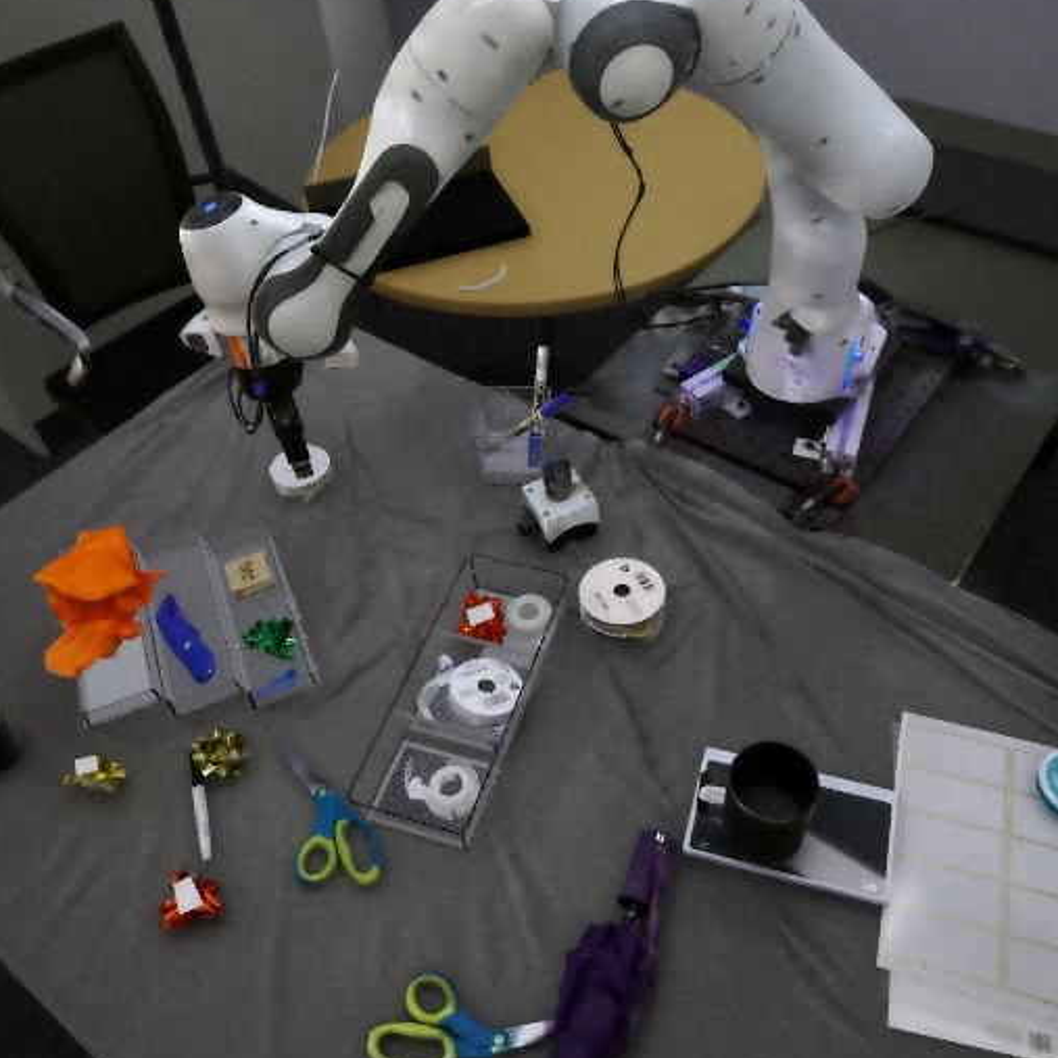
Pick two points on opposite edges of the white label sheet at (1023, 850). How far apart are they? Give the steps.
Physical size ≈ 29.9 cm
Opposite edges: (1004, 1037), (1034, 743)
Size in the image = √((1034 - 1004)² + (1037 - 743)²) = 296 px
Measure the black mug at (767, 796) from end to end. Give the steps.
Physical size ≈ 11.2 cm
Opposite edges: (724, 835), (809, 759)
Size in the image = √((809 - 724)² + (835 - 759)²) = 114 px
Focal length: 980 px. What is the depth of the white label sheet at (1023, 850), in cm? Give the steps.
Distance from the camera = focal length · physical size / size in the image = 980 · 29.9 / 296 = 99.0 cm
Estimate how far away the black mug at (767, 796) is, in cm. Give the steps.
Distance from the camera = focal length · physical size / size in the image = 980 · 11.2 / 114 = 96.3 cm
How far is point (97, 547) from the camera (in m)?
1.120
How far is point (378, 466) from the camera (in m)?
1.371
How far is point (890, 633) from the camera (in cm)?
113.9
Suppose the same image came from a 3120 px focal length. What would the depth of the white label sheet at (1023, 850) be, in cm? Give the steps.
Distance from the camera = focal length · physical size / size in the image = 3120 · 29.9 / 296 = 315.2 cm
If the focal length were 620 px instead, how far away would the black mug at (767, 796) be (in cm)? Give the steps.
Distance from the camera = focal length · physical size / size in the image = 620 · 11.2 / 114 = 60.9 cm
